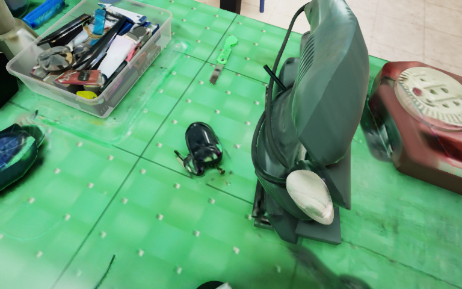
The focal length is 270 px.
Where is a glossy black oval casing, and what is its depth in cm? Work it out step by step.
Location: (207, 139)
Edge pixels: (195, 121), (200, 175)
Apparent size = √((200 − 195)² + (175 − 121)²) = 54 px
Actual size ≈ 7.2 cm
Depth = focal length × actual size / apparent size = 270 × 7.2 / 54 = 36.0 cm
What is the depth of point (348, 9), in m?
0.232
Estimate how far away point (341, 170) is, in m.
0.236
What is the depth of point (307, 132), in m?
0.197
